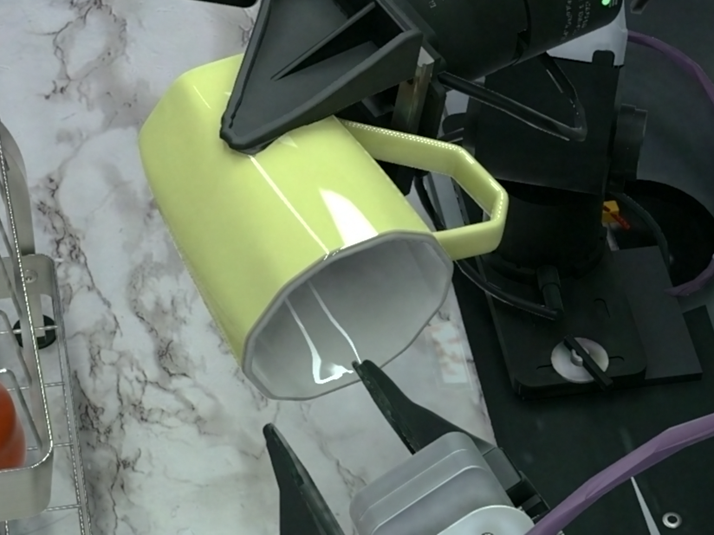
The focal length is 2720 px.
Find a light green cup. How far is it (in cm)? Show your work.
Location: (284, 272)
Opposite edges: (163, 96), (425, 326)
Size in pixels = √((425 - 163)² + (326 - 96)²) = 349 px
Actual size ≈ 12.7 cm
Depth = focal length · actual size / size in pixels = 2720 · 12.7 / 349 = 99.0 cm
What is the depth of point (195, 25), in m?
1.593
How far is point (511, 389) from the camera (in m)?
1.404
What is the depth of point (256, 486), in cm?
135.8
